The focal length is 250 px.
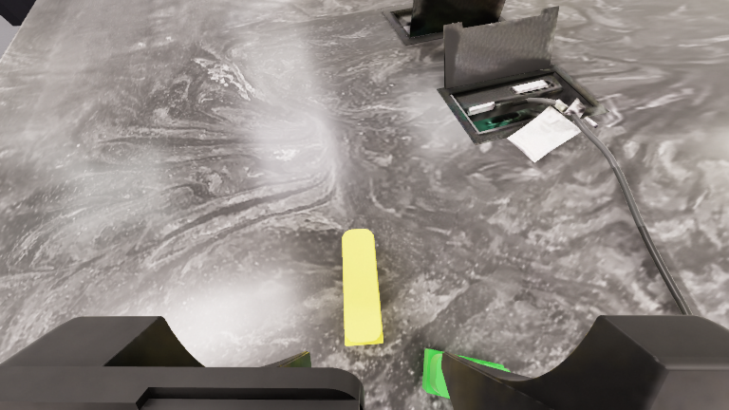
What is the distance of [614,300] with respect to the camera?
0.252m

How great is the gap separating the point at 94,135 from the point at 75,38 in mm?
304

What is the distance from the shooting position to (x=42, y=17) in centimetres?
52.5

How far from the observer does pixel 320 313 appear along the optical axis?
249 millimetres

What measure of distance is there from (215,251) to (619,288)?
0.431m

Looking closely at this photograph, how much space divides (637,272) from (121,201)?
0.599m

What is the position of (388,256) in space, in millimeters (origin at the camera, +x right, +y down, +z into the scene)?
(27, 57, 276)

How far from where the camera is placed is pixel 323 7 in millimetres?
538

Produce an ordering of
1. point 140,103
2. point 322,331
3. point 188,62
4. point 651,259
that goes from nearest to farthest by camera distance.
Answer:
point 322,331, point 651,259, point 140,103, point 188,62

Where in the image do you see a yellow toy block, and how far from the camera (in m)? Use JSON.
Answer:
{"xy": [356, 261], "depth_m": 0.215}

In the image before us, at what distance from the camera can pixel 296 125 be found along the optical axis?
371mm

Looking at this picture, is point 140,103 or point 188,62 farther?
point 188,62

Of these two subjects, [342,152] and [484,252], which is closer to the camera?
[484,252]

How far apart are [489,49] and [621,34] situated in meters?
0.318

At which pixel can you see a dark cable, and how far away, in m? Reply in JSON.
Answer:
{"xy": [620, 176], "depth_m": 0.300}

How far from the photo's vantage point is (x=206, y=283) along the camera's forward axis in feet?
0.865

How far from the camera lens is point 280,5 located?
21.37 inches

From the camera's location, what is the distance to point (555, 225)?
0.292 metres

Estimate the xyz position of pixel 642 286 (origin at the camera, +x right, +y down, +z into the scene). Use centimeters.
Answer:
(28.7, 8.4, 25.9)
